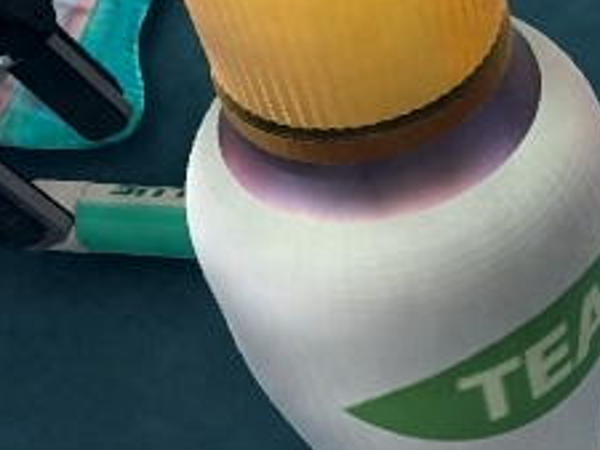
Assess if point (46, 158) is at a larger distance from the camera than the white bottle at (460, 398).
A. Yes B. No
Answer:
A
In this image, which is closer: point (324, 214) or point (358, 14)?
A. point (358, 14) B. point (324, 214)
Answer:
A
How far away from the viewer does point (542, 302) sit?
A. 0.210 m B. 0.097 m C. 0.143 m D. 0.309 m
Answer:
C
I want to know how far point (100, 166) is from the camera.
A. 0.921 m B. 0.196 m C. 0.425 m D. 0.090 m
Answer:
C
